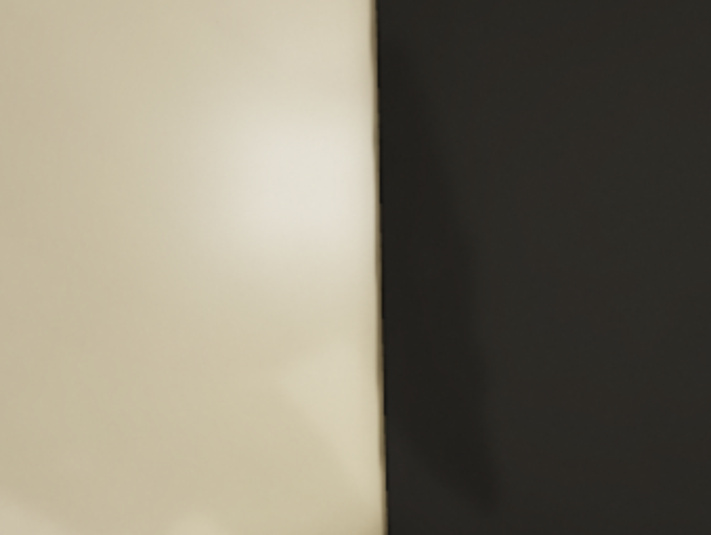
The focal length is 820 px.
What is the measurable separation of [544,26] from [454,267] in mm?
60

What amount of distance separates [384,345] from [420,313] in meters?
0.010

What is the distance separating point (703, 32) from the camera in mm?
205

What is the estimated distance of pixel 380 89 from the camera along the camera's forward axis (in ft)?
0.550

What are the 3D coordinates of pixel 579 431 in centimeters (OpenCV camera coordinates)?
(5.5, 4.0, 19.9)

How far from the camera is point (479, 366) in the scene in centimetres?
18.5

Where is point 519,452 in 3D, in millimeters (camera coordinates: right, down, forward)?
(38, 43, 192)

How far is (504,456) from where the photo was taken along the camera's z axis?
190 millimetres

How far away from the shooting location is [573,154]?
0.190 metres

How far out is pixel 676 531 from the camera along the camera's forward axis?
0.713 ft

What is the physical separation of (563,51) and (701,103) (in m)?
0.048

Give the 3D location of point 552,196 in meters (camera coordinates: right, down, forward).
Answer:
(0.046, -0.017, 0.189)

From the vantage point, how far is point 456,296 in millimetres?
180

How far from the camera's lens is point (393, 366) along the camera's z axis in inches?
6.91

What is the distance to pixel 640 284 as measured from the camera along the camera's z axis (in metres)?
0.203
